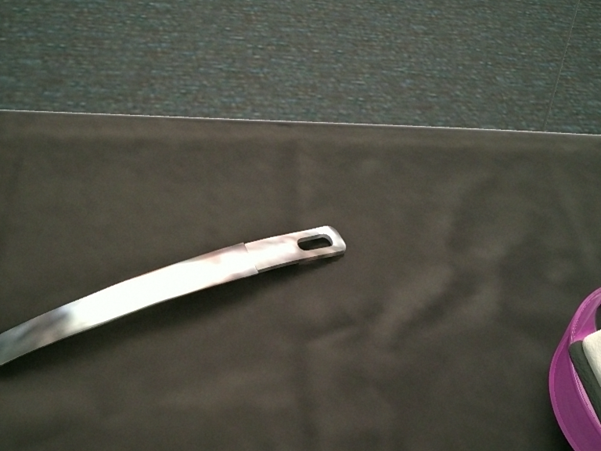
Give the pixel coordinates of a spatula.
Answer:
[244, 263]

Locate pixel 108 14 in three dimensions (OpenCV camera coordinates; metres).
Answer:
(-0.413, -0.453, 1.256)

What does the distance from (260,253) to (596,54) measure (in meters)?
1.440

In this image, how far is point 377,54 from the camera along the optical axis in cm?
132.7

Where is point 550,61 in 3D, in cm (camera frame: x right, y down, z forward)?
(60.6, -39.7, 141.7)

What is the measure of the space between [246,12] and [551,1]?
0.832m

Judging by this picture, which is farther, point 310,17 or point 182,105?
point 310,17

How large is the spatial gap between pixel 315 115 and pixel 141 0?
48.5cm

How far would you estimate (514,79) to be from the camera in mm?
1357

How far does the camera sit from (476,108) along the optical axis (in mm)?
1282

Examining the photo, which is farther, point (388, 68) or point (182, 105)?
point (388, 68)

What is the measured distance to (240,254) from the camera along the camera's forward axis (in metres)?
0.322

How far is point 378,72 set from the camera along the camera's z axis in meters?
1.294

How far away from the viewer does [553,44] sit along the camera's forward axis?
145.7 cm

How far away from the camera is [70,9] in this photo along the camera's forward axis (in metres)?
1.246

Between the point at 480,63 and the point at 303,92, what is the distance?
45.1cm

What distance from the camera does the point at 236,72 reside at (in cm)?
122.3

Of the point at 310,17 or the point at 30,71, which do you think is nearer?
the point at 30,71
